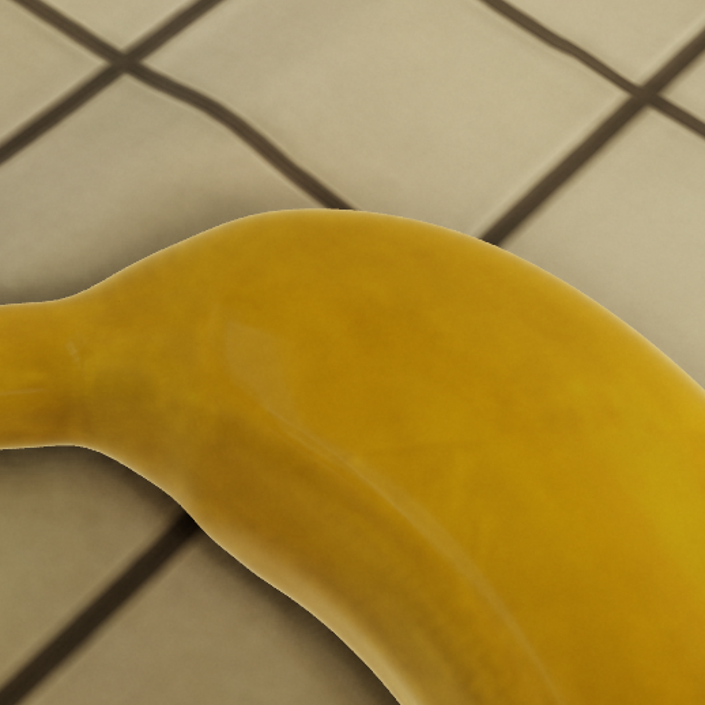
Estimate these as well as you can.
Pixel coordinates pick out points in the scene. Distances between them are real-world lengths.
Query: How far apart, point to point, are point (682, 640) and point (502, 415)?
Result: Approx. 2.4 cm.
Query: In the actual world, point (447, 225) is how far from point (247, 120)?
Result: Approx. 2.6 cm.
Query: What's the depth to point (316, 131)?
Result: Approx. 23.0 cm.
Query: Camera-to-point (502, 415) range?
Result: Approx. 16.5 cm.
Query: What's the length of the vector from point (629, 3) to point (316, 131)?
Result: Approx. 4.6 cm.
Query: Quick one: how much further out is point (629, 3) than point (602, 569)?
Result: Approx. 9.4 cm.
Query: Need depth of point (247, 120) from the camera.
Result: Approx. 22.8 cm.
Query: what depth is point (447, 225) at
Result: Approx. 22.5 cm.
